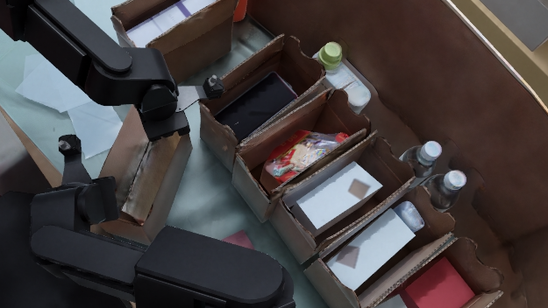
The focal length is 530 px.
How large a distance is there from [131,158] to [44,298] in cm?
52.2

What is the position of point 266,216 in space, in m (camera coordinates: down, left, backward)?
(0.122, 0.015, -1.031)

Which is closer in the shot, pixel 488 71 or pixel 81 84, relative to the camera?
pixel 81 84

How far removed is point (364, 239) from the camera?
3.050ft

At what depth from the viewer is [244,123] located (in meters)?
1.034

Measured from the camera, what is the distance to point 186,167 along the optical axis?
3.577 feet

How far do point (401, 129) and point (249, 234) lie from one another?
1.203ft

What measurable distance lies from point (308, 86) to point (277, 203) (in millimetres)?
262

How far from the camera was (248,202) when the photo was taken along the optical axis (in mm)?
1062

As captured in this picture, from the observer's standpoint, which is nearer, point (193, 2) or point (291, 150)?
point (291, 150)

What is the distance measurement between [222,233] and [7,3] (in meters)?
0.563

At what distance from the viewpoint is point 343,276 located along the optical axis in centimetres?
90.1

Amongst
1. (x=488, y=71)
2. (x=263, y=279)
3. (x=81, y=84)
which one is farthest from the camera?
(x=488, y=71)

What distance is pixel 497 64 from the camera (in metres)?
0.773

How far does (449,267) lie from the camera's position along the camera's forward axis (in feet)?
3.158

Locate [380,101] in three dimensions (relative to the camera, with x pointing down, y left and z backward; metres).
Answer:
(-0.105, -0.211, -1.055)

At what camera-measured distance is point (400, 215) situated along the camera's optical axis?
96.9 cm
